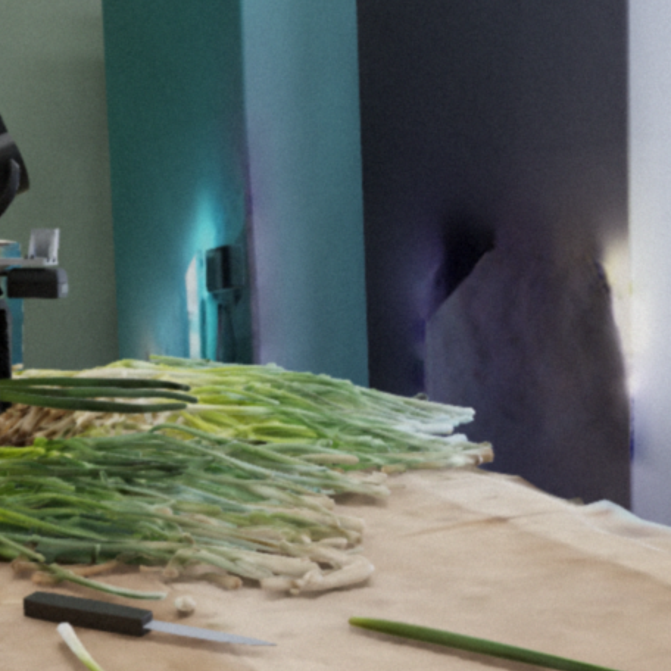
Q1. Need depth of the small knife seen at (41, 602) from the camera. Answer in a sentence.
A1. The small knife seen at (41, 602) lies at roughly 0.628 metres from the camera.

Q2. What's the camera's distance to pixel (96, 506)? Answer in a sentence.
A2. Along the camera's viewing axis, pixel (96, 506) is 0.752 metres out.

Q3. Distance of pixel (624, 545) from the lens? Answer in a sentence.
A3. Pixel (624, 545) lies at roughly 0.804 metres from the camera.

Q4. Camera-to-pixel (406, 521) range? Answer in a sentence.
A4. From the lens, pixel (406, 521) is about 0.877 metres away.

